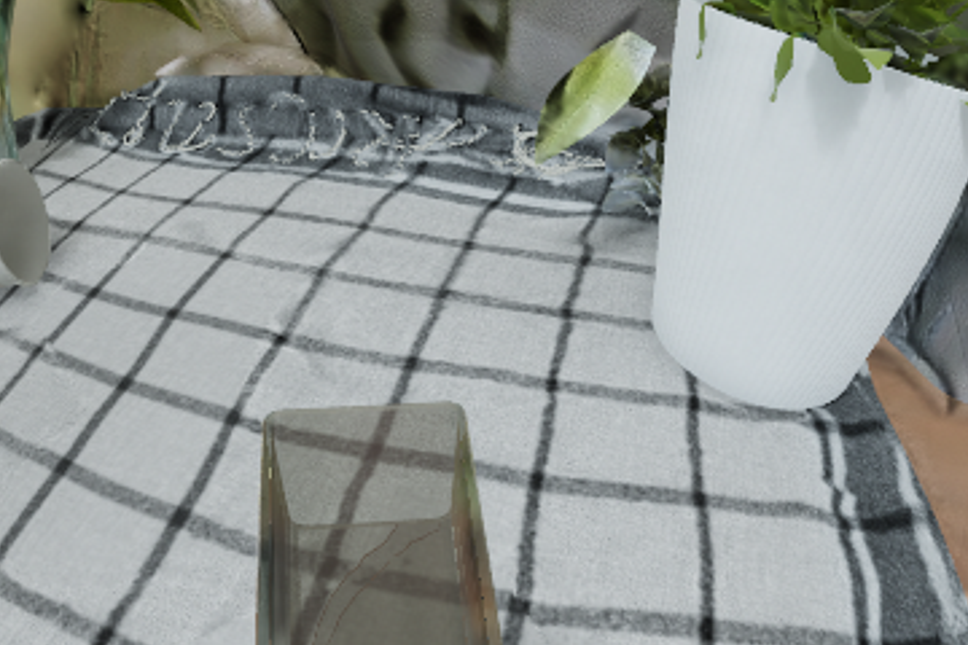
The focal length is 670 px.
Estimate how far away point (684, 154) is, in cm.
24.4
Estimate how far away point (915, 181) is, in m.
0.182
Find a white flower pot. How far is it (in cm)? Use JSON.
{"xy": [851, 170], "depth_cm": 18.8}
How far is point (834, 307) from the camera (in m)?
0.225
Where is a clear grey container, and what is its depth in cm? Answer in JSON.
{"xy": [391, 509], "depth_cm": 15.9}
